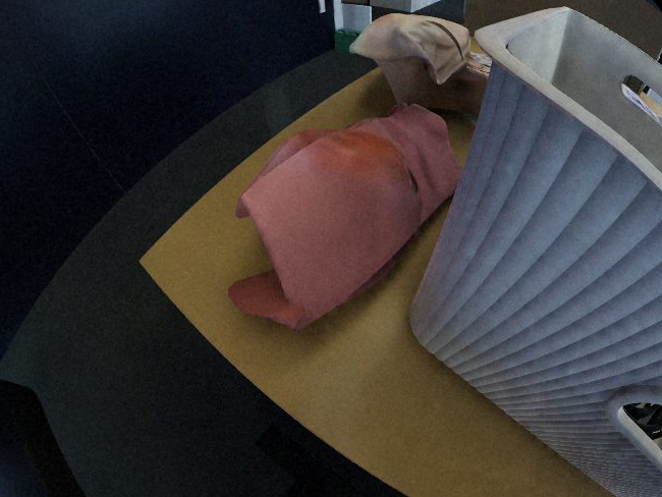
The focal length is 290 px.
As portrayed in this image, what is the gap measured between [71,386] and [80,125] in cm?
125.7

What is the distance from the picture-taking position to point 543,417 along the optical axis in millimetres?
98

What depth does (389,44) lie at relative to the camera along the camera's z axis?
181 mm

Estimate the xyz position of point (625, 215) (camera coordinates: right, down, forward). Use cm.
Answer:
(5.1, -0.7, 3.2)

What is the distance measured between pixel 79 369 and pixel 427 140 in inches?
60.18

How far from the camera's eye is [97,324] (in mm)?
1006

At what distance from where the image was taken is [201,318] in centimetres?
18.4

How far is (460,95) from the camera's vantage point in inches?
10.20

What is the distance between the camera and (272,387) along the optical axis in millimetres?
159

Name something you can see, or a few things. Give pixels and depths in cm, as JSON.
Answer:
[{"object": "pinkish red cloth", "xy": [320, 187], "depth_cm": 14.2}, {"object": "cream clothing", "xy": [428, 74], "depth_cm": 21.7}]

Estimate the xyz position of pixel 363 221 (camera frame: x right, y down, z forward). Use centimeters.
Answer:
(1.6, -1.3, 14.4)

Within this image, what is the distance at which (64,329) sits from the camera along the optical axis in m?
0.991

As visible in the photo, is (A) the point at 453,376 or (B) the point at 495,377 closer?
(B) the point at 495,377

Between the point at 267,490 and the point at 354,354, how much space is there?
2.963ft

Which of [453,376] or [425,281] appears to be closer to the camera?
[425,281]

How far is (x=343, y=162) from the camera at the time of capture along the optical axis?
0.146 metres

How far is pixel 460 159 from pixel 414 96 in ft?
0.243

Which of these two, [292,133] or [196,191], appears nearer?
[292,133]
